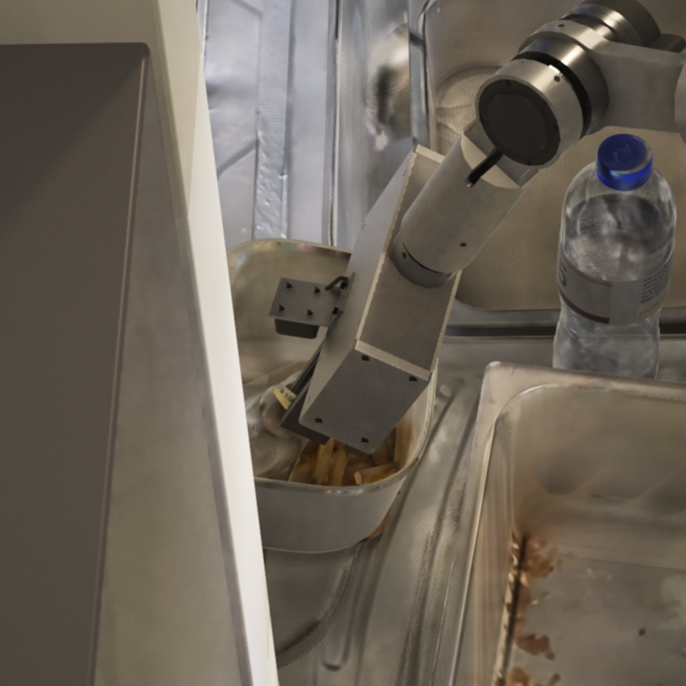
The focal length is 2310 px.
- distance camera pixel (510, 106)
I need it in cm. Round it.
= 109
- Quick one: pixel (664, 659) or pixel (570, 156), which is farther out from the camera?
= pixel (570, 156)
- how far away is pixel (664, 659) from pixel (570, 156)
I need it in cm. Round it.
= 49
